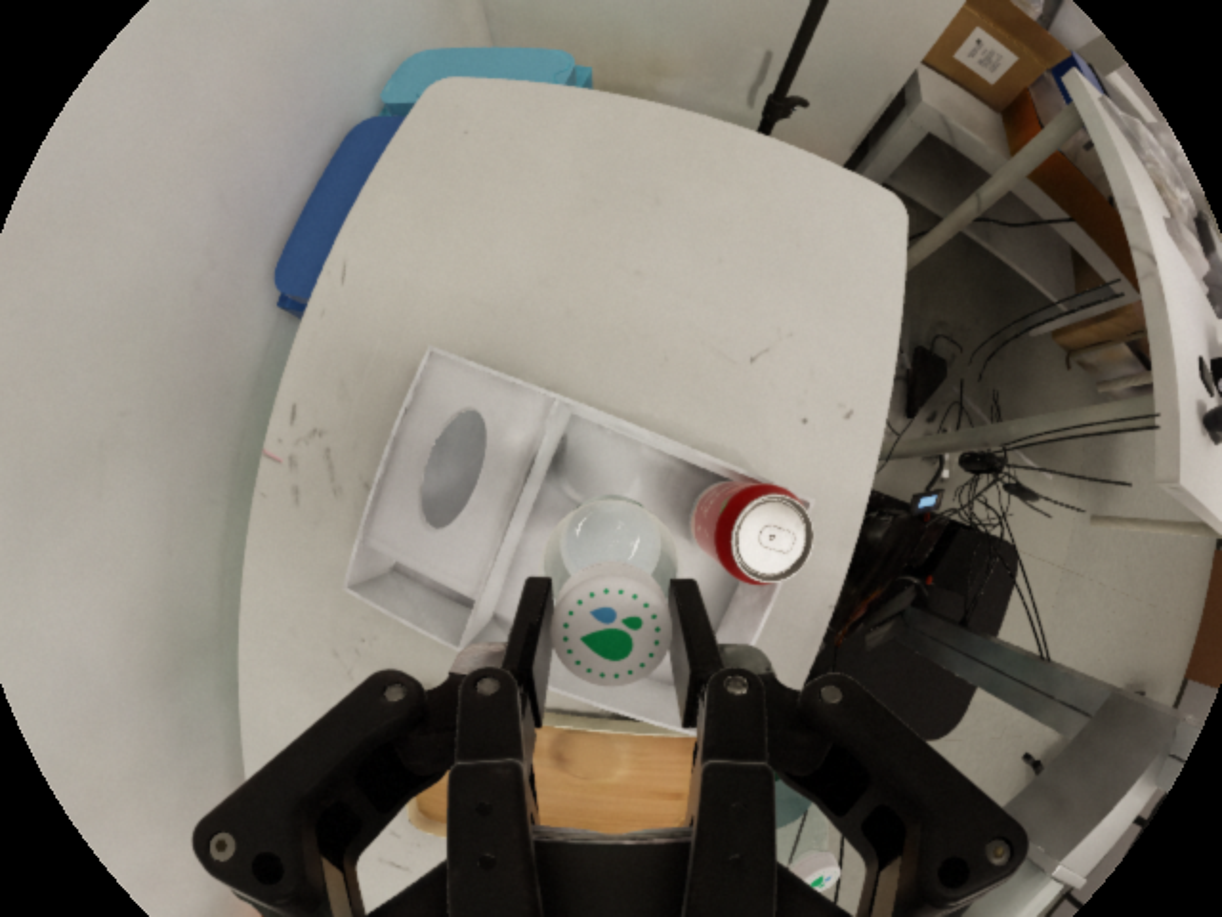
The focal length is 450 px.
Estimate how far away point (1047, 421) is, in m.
0.425
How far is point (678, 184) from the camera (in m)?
0.382
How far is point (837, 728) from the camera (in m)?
0.064
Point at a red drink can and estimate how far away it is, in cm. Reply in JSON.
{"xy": [772, 532], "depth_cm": 25.6}
